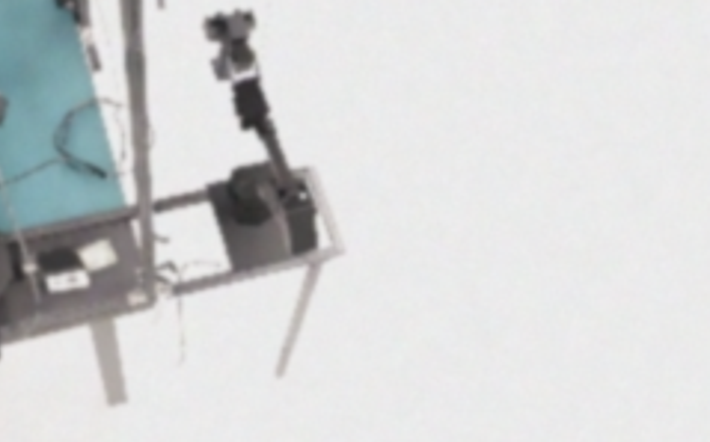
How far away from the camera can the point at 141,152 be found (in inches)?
46.48

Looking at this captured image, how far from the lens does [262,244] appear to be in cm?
169.0

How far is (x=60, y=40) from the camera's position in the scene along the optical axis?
6.002 ft

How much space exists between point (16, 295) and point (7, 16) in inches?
23.39

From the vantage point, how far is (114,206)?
66.72 inches

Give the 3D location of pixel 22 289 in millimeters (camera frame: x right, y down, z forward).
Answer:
(-580, 118, 1599)

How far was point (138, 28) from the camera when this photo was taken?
954mm

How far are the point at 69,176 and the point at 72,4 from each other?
1.251ft

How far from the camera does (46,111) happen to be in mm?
1760

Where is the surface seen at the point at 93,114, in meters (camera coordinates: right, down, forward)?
(-0.499, -0.203, 1.775)

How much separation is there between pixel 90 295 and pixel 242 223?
0.296 metres

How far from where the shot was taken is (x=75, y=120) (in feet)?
5.783

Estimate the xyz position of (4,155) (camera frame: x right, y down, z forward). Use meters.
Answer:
(-0.647, -0.121, 1.704)

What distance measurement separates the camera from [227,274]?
1.659 m

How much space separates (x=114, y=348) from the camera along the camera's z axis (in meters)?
1.899

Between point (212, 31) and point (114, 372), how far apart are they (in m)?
0.874

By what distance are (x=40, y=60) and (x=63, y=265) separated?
0.446 m
